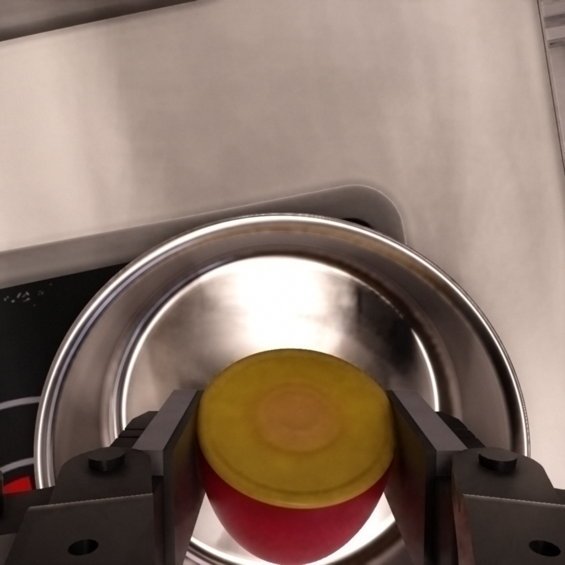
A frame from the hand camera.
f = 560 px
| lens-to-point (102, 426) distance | 135 mm. |
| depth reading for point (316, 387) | 114 mm. |
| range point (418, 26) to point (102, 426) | 125 mm. |
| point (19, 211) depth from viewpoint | 141 mm. |
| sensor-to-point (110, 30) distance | 137 mm. |
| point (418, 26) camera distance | 137 mm. |
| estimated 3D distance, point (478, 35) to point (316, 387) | 95 mm. |
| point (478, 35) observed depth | 137 mm. |
